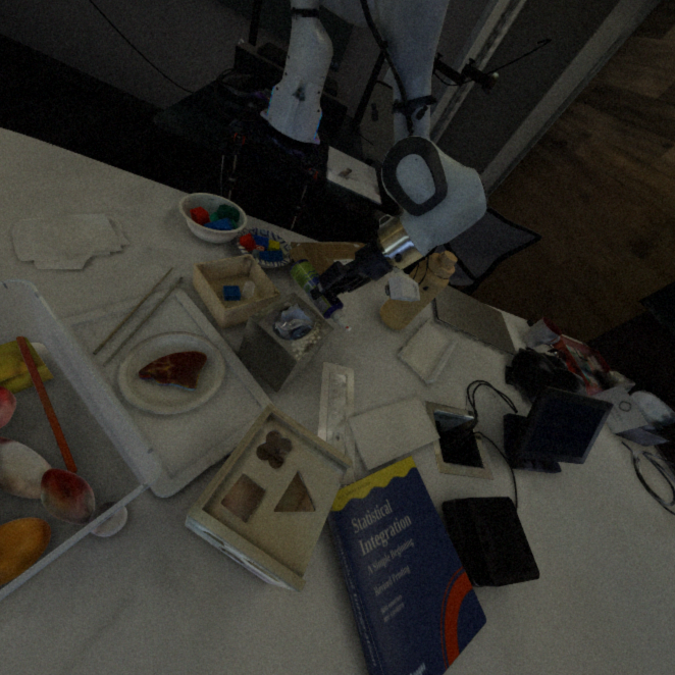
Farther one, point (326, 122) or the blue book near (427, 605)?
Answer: point (326, 122)
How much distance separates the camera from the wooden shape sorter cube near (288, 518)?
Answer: 0.327 metres
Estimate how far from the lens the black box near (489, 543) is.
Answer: 0.475 metres
